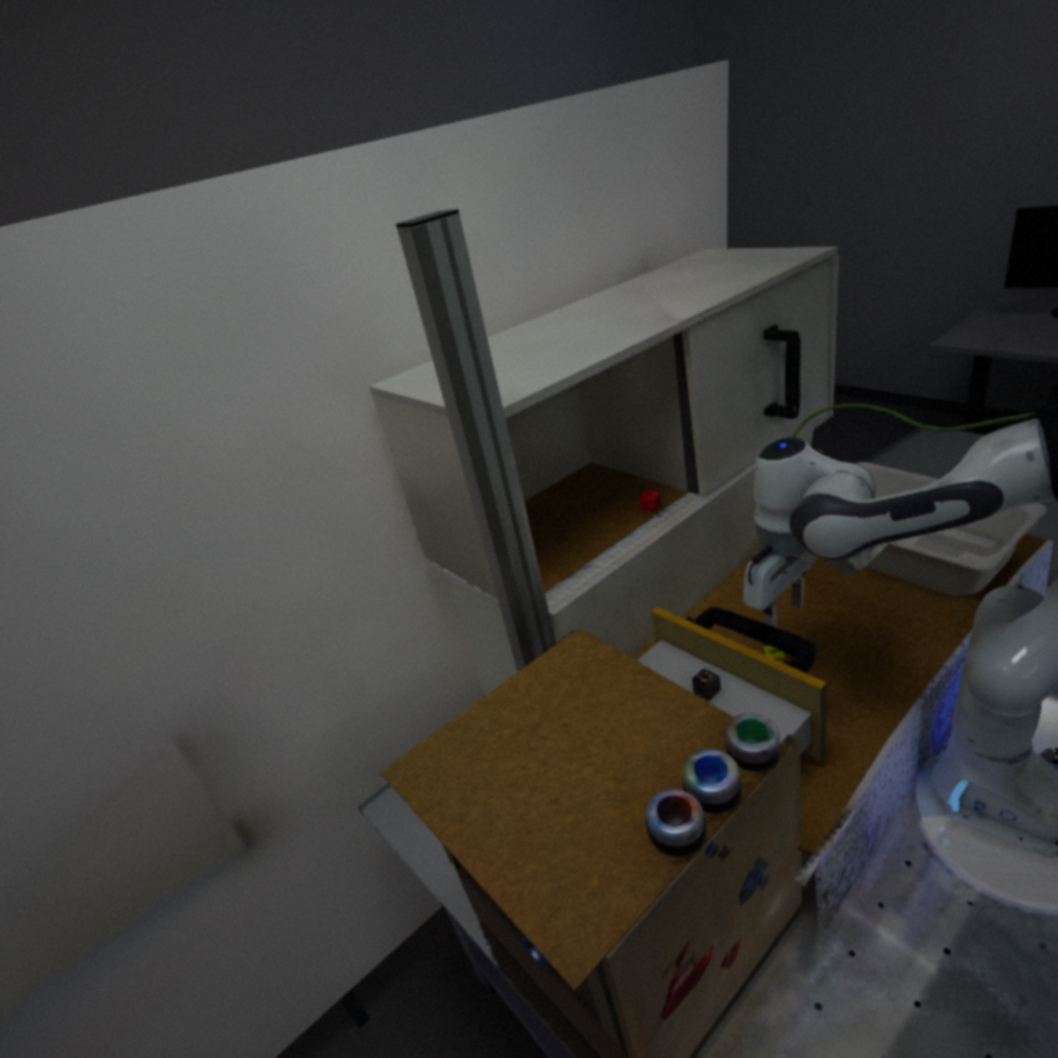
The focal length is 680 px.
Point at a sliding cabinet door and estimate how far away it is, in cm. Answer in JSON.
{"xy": [751, 349], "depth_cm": 141.8}
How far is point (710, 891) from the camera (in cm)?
86.2
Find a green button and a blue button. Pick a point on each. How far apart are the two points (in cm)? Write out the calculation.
Green button: at (756, 758), depth ≈ 87.4 cm
Blue button: at (725, 801), depth ≈ 83.9 cm
Difference across the image ≈ 6.5 cm
Depth difference = 87.4 − 83.9 = 3.5 cm
Total distance = √(difference across the image² + depth difference²) = √(6.5² + 3.5²) = 7.4 cm
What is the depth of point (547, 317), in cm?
146.1
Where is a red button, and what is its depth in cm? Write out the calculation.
Pixel: (688, 841)
Edge pixels: (646, 823), (704, 823)
Size in pixels = 704 − 646 = 58 px
True size ≈ 6.8 cm
Distance = focal length × true size / size in pixels = 680 × 6.8 / 58 = 79.7 cm
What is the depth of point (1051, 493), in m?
0.860
